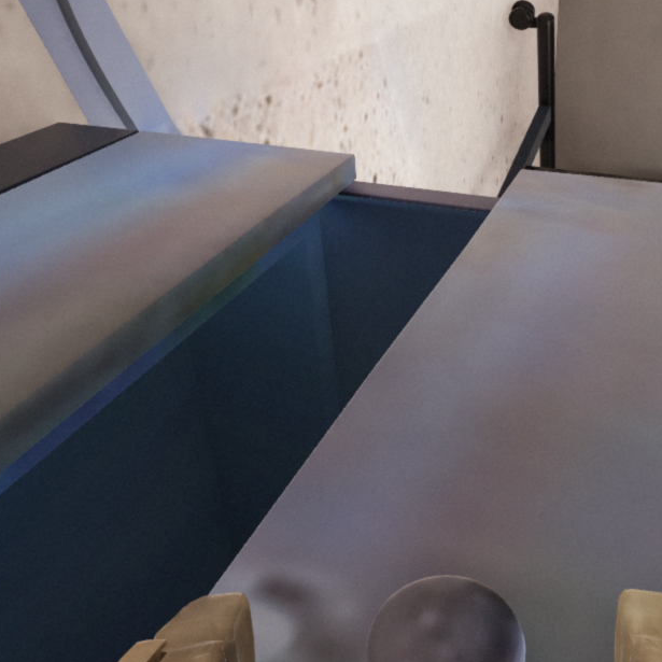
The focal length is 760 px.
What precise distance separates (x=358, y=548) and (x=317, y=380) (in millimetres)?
297

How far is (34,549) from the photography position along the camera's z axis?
0.44m

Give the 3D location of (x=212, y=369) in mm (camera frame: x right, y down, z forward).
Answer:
(-75, 25, 524)

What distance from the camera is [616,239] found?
1.042ft

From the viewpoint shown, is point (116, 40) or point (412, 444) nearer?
point (412, 444)

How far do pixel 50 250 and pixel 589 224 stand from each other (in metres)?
0.24

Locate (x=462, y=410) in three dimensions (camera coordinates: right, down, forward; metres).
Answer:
(0.041, 0.024, 0.229)

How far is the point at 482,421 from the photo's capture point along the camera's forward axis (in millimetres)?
224

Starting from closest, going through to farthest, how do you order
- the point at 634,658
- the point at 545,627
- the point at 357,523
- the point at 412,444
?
the point at 634,658 < the point at 545,627 < the point at 357,523 < the point at 412,444

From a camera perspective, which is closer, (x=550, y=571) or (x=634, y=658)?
(x=634, y=658)

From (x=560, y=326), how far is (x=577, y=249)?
66 mm

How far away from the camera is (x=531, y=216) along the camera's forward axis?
345 millimetres

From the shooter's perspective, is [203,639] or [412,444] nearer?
[203,639]

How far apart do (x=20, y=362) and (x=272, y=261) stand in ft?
0.50

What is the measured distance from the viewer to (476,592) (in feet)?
0.47

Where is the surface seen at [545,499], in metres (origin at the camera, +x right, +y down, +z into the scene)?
(0.056, 0.044, 0.194)

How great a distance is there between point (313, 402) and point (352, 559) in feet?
1.02

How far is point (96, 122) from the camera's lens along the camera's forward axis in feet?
1.88

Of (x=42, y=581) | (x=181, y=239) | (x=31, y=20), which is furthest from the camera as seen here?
(x=31, y=20)

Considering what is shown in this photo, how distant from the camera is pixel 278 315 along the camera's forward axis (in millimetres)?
472

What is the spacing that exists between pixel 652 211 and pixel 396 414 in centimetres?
19.0

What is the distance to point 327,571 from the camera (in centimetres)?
18.5

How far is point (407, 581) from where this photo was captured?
179 mm
